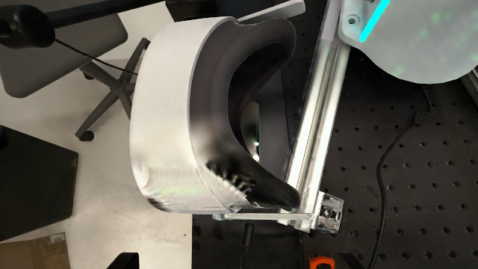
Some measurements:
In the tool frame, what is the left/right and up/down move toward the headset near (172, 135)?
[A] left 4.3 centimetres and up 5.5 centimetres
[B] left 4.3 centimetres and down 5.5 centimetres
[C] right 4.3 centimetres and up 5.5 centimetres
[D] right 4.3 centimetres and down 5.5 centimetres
A
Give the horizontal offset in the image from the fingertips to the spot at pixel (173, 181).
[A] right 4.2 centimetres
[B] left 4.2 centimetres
B
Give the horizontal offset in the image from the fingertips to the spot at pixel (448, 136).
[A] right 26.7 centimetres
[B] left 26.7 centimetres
A
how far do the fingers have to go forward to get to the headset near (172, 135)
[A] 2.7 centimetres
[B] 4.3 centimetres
B
